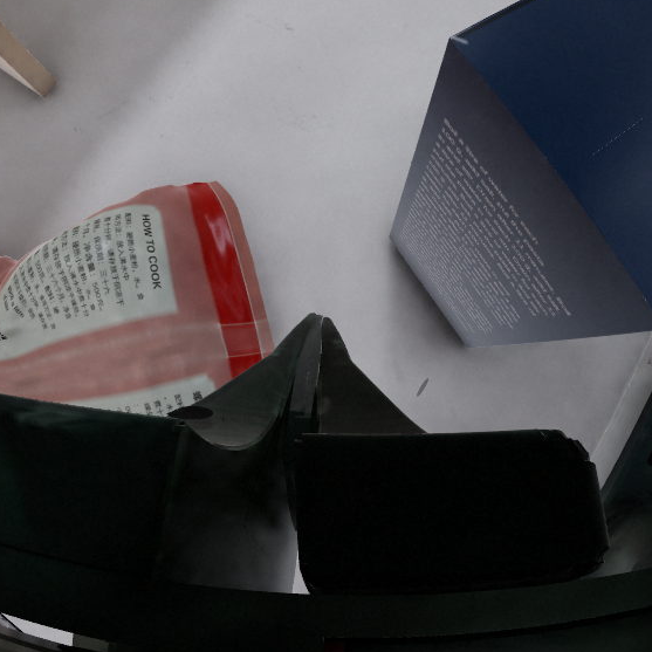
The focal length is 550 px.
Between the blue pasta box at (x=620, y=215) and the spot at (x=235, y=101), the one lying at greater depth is the spot at (x=235, y=101).
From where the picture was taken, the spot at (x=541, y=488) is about 3.3 centimetres away.
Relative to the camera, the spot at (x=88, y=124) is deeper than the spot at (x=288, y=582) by 19.1 centimetres.
